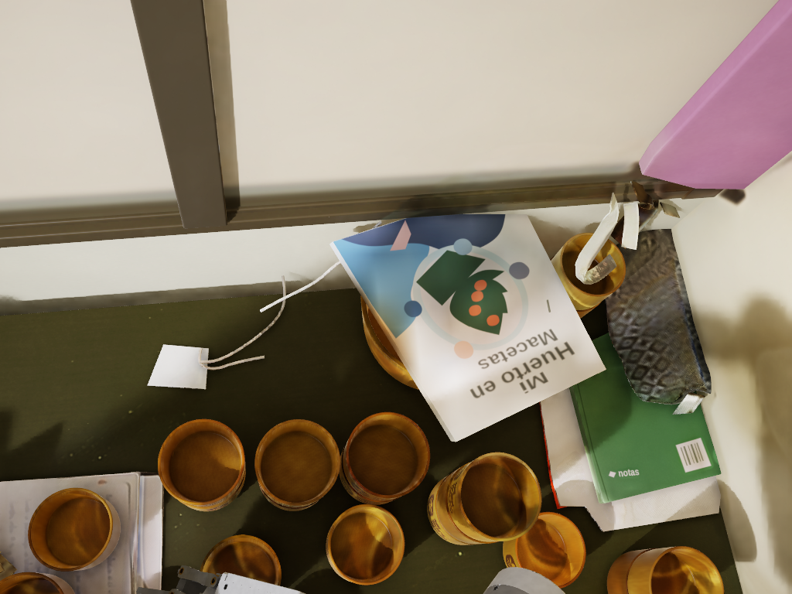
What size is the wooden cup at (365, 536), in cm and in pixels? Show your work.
Physical size: about 8.3 cm
Endpoints: (365, 504), (365, 584)
Size in pixels = 584 - 504 = 80 px
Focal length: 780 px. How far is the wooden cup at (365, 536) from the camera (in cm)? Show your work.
Depth = focal length * physical size / size in pixels = 780 * 8.3 / 80 = 80.9 cm
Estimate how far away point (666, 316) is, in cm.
100.2
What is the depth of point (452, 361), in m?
0.875
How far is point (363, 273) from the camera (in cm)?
85.5
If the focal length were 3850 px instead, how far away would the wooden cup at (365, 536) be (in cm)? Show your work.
Depth = focal length * physical size / size in pixels = 3850 * 8.3 / 80 = 399.4 cm
